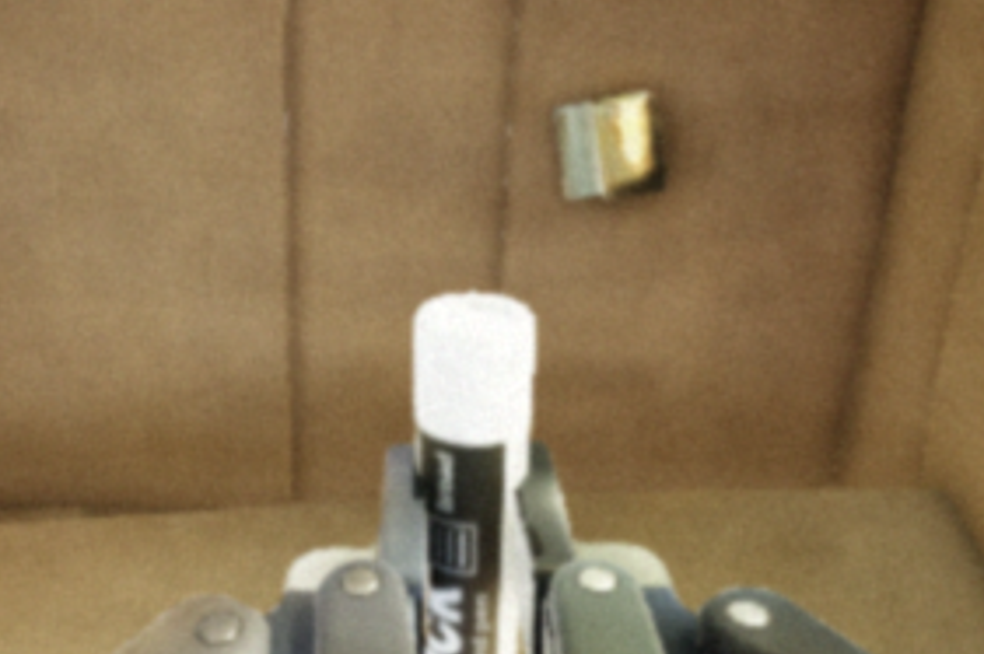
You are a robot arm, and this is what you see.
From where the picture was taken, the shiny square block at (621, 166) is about 41cm away.
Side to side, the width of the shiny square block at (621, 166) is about 4cm.
